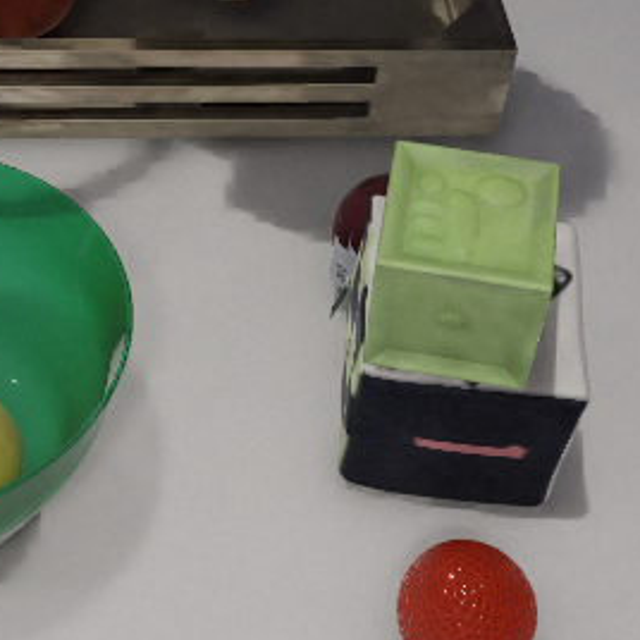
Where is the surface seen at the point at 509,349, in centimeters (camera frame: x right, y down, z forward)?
(6.0, 0.9, 46.8)

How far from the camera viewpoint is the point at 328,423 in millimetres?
557

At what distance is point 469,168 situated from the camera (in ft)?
1.539

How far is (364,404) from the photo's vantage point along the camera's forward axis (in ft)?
1.628

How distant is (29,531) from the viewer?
51.4 cm

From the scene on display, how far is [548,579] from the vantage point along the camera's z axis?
526mm

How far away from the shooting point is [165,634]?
49.5 centimetres

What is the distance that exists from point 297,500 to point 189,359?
0.244 ft

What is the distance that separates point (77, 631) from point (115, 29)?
0.309 m

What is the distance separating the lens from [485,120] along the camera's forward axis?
0.660 metres

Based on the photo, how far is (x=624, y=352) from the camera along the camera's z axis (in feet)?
1.956

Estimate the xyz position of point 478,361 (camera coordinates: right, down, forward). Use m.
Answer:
(0.051, 0.013, 0.476)

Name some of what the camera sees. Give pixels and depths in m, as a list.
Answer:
- light green toy block (462, 318): 0.459 m
- red toy strawberry (478, 612): 0.467 m

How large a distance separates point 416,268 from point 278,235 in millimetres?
183
